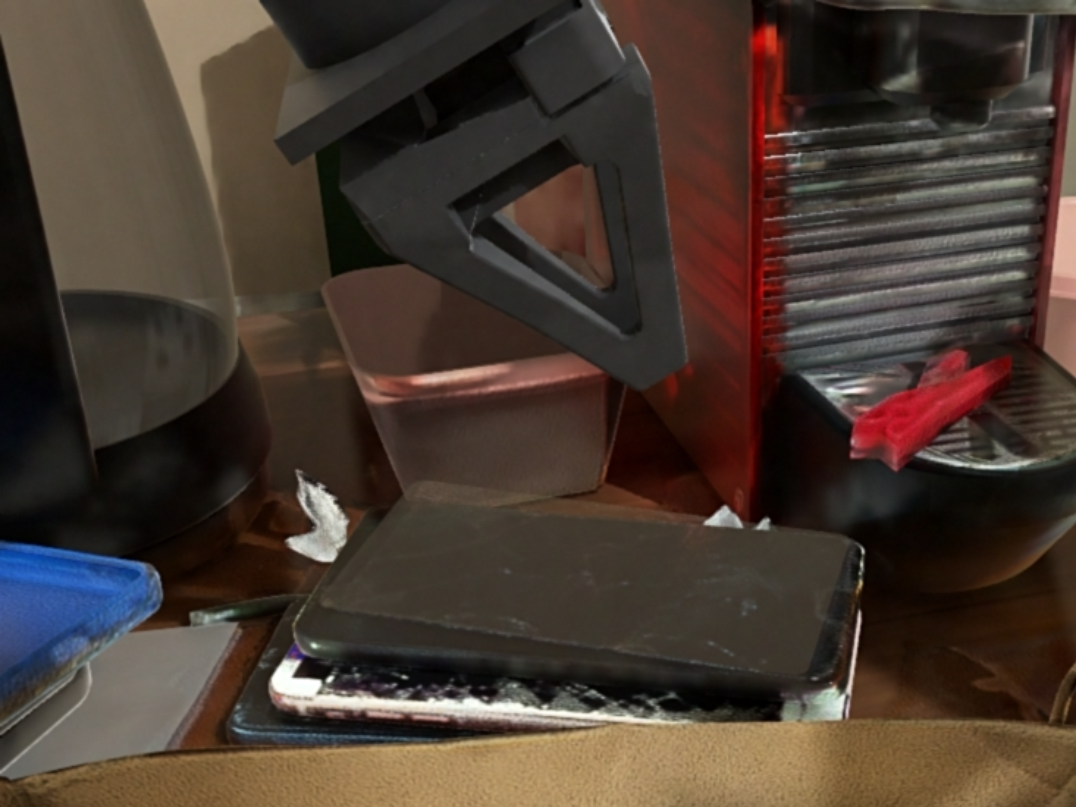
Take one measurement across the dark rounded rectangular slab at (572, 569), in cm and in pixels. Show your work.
Real size ≈ 14.1 cm
Opposite edges: (365, 540), (829, 606)
Size in pixels = sqrt((829 - 365)^2 + (606 - 540)^2) = 469 px
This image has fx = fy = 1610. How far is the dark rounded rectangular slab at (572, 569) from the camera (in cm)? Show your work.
Distance from the camera = focal length * real size / size in pixels = 1610 * 14.1 / 469 = 48.4 cm
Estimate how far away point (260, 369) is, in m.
0.66
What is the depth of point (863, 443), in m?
0.47
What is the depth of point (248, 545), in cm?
53.8
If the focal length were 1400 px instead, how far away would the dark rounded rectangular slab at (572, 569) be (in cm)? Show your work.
Distance from the camera = focal length * real size / size in pixels = 1400 * 14.1 / 469 = 42.1 cm
